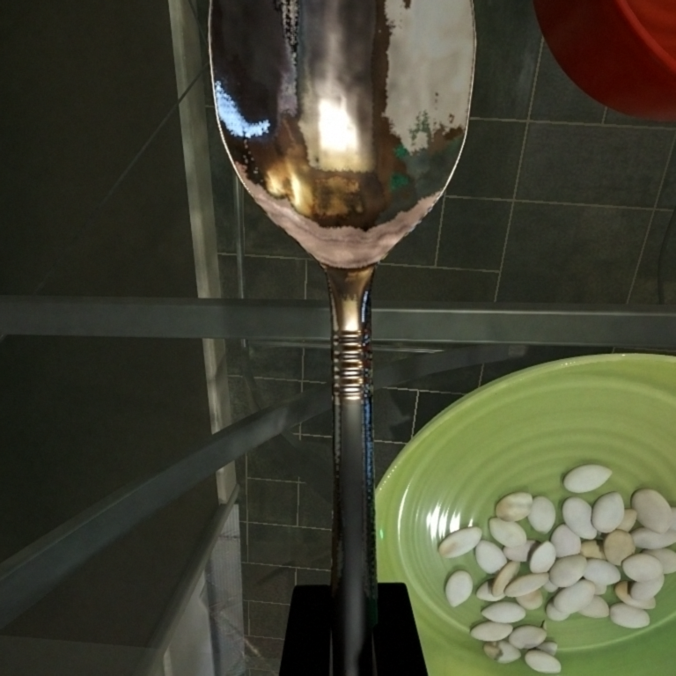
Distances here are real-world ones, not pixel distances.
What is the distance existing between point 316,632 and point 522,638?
19.2 cm

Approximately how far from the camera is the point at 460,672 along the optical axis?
0.187 meters

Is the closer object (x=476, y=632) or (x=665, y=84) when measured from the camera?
(x=665, y=84)

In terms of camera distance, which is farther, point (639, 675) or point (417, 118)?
point (639, 675)

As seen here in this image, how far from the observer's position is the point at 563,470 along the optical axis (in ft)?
0.536

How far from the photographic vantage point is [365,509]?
57 millimetres

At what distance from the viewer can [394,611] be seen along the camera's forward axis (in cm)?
6.2

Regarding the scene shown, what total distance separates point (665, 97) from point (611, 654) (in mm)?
245

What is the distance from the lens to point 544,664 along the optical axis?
0.611 feet

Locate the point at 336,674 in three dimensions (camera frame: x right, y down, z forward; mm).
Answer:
(0, 52, 59)

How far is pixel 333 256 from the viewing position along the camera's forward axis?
2.44 inches

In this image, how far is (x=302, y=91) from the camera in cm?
6.9

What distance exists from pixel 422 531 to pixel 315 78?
0.592 feet

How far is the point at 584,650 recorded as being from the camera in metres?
0.192

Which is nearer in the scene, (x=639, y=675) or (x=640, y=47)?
(x=640, y=47)

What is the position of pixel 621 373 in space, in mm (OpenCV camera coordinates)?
(111, 14, 148)

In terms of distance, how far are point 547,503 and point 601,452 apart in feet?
0.103

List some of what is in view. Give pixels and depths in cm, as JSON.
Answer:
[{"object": "spoon", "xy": [351, 135], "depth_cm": 7.2}, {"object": "pumpkin seed", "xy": [618, 544], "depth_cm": 16.5}]
